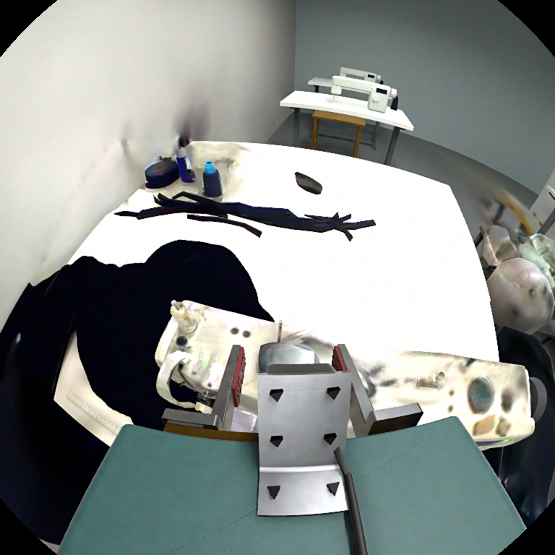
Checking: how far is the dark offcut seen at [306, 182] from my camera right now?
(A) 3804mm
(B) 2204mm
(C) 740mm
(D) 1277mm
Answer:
C
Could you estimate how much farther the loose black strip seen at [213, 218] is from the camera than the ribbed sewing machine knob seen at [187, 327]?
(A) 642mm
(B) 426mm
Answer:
B
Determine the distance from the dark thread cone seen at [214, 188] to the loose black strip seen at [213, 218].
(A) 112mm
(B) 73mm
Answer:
A
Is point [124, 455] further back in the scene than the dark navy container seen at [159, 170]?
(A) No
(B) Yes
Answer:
A
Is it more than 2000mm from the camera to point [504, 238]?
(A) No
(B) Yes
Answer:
A
